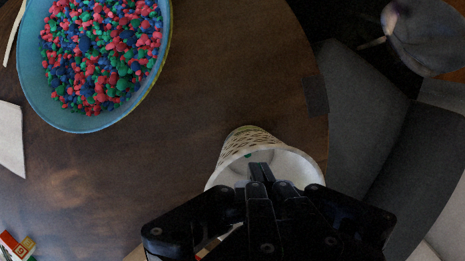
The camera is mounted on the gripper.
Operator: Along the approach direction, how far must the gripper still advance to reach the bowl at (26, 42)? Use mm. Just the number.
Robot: 17
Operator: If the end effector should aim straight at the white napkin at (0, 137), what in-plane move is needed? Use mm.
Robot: left 411 and up 13
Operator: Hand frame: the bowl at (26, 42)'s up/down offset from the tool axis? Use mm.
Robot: up 131
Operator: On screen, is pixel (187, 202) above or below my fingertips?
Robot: below
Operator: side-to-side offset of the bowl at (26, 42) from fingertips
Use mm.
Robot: left 232
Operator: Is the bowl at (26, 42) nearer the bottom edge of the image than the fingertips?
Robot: no
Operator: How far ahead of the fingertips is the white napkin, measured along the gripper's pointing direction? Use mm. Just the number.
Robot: 80
